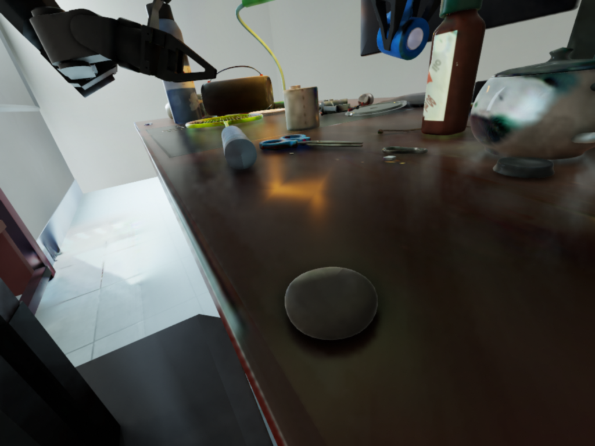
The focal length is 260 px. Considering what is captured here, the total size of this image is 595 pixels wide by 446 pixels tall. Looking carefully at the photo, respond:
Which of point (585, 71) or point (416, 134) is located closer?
point (585, 71)

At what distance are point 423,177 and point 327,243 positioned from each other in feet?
0.341

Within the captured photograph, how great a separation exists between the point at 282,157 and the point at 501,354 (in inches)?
9.79

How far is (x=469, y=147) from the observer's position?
23.6 centimetres

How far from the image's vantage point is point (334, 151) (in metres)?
0.279

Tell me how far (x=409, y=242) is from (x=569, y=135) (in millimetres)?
147

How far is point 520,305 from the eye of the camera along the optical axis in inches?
3.01

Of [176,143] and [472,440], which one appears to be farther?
[176,143]

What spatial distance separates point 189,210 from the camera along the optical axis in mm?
170

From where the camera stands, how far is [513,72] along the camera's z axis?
0.582ft

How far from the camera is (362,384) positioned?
2.41 inches

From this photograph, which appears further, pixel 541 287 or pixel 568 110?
pixel 568 110

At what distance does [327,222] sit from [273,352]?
0.077 m

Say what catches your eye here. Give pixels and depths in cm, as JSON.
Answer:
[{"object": "black portable loudspeaker", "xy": [235, 101], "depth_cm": 95.0}, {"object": "brown bottle", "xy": [451, 79], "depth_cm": 26.1}, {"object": "blue handled scissors", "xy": [265, 144], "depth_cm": 31.3}, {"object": "blue roll", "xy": [405, 45], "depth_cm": 37.4}, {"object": "dark grey teapot lid", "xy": [558, 56], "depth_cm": 17.6}]

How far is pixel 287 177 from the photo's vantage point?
21.2cm

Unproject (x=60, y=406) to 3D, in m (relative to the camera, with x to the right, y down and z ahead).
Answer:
(-0.380, 0.295, 0.416)

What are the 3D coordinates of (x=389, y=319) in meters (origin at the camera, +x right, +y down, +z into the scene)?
(0.027, 0.028, 0.077)

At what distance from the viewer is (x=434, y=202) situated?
0.469 ft
